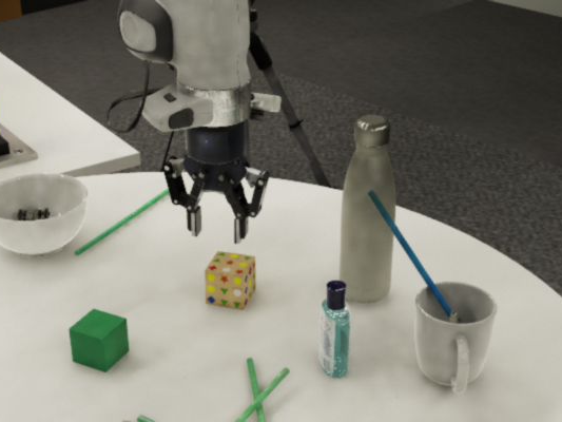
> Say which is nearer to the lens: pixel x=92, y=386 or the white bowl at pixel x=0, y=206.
pixel x=92, y=386
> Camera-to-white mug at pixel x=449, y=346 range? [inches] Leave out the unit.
43.0
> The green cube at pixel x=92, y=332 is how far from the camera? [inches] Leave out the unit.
45.1
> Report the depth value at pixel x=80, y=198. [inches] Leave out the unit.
56.5
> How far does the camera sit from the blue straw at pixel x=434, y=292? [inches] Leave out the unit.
44.9
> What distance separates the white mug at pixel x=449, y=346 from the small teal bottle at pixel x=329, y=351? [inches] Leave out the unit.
5.5
